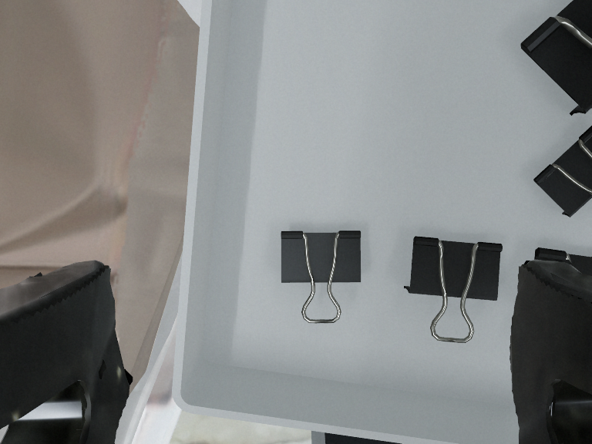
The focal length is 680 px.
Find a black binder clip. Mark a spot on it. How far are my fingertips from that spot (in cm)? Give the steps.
Where the fingertips would meet: at (314, 314), depth ~ 7.6 cm
Black binder clip: at (341, 257), depth ~ 16.3 cm
Forward = object depth - fingertip depth = 16.3 - 7.6 = 8.7 cm
Right of the fingertips ~ 0.9 cm
Down from the fingertips ~ -0.2 cm
Distance = sqrt(forward**2 + right**2 + down**2) = sqrt(8.7**2 + 0.9**2 + (-0.2)**2) = 8.7 cm
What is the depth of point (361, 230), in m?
0.168
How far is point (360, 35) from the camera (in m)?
0.157
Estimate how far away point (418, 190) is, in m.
0.165
